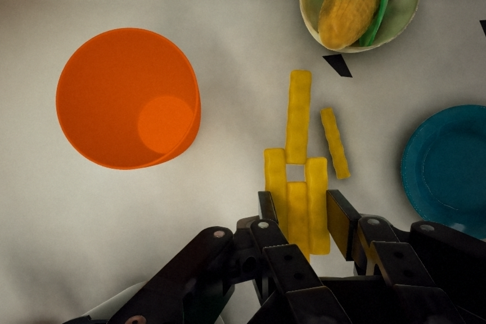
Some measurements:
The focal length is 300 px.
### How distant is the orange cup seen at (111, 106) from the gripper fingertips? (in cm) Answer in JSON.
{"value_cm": 14.3}

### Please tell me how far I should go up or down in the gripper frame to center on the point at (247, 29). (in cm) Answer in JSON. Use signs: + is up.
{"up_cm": 10.7}

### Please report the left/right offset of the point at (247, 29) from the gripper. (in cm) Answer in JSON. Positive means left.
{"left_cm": 2.6}

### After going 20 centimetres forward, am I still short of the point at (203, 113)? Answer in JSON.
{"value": false}

